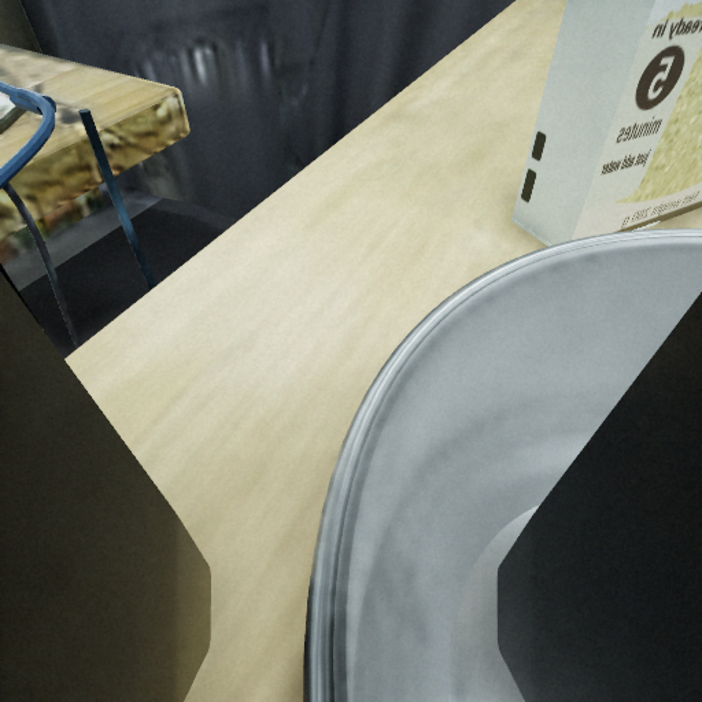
Operator: How much left-right adjustment before the fingers are lined up with the spot at (x=381, y=226)?
Robot: Right by 1.1 centimeters
Operator: Still short of the spot at (x=625, y=124) after the jaws advance 20 centimeters straight ahead?
Robot: No
Operator: Relative to my fingertips, how far to the side is the spot at (x=625, y=124)?
Robot: Right by 8.0 centimeters
Operator: how far up or down should you move the gripper, in its own frame, to line up on the spot at (x=388, y=321)?
Robot: Up by 4.7 centimeters
Operator: How far past the fingertips, in the pointing direction, is the spot at (x=388, y=321)?
Robot: Around 7.5 centimeters
Operator: how far forward along the gripper's axis is the spot at (x=381, y=226) relative to the finger tips
Robot: Around 11.1 centimeters
